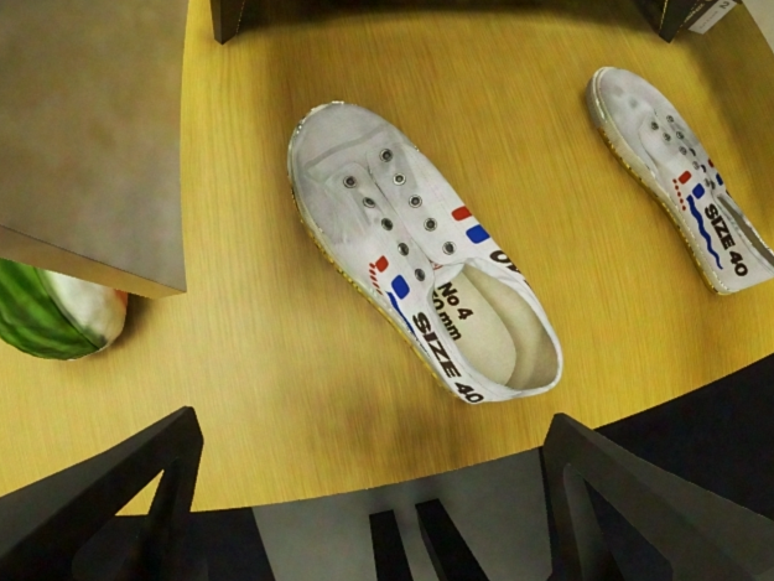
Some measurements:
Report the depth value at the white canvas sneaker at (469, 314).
From where the picture was taken, the white canvas sneaker at (469, 314) is about 0.280 m away.
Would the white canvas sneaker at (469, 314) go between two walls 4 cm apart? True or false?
false
